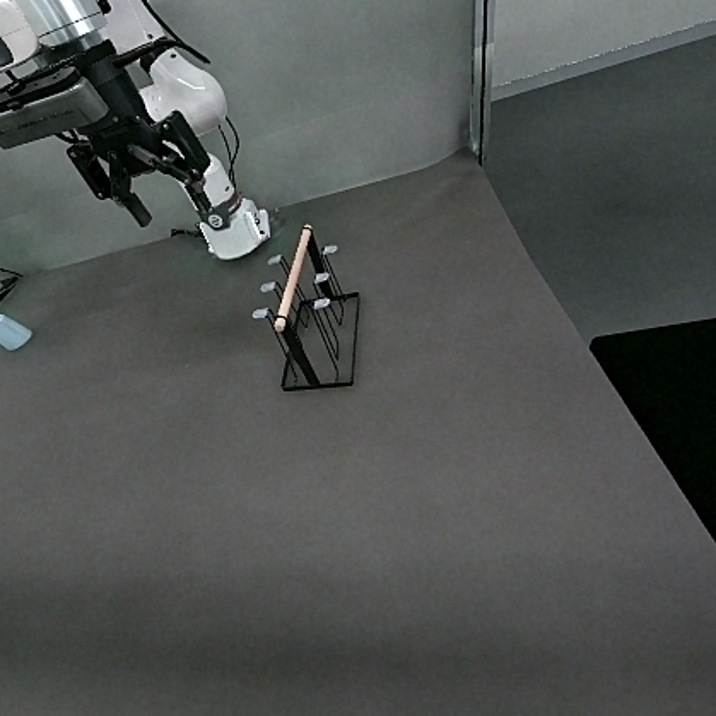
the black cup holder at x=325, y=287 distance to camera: 74.3 centimetres
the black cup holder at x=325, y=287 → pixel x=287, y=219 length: 42.8 centimetres
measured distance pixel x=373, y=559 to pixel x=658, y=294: 164.3 centimetres
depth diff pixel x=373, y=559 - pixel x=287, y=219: -58.5 centimetres
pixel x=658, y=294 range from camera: 152.4 centimetres
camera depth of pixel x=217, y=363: 73.2 centimetres
